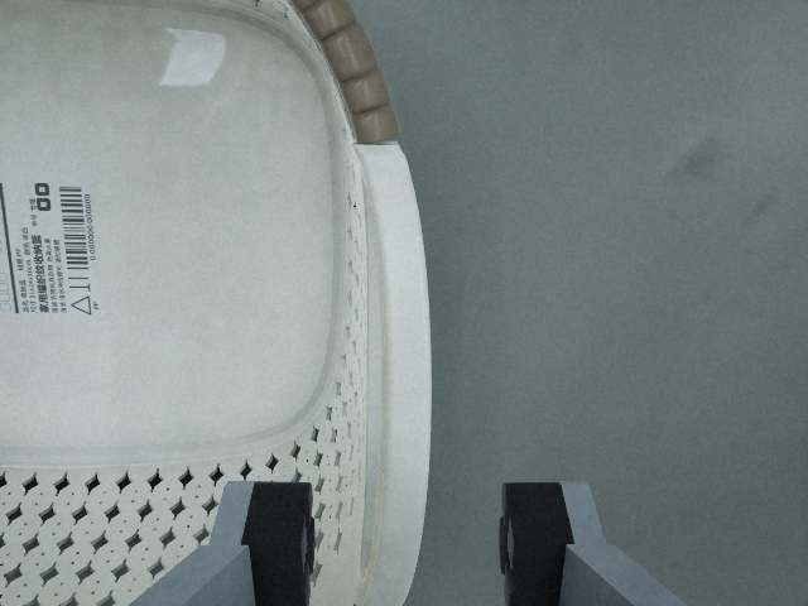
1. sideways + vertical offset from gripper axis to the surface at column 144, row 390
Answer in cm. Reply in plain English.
To line the gripper up with the surface at column 144, row 390 in its own frame, it should move 10 cm left and 9 cm down.
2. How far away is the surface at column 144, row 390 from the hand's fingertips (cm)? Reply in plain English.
From the fingertips, the distance to the surface at column 144, row 390 comes to 22 cm.
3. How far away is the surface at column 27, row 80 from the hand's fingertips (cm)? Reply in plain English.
From the fingertips, the distance to the surface at column 27, row 80 comes to 24 cm.
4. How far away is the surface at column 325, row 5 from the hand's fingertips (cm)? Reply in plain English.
From the fingertips, the distance to the surface at column 325, row 5 comes to 9 cm.
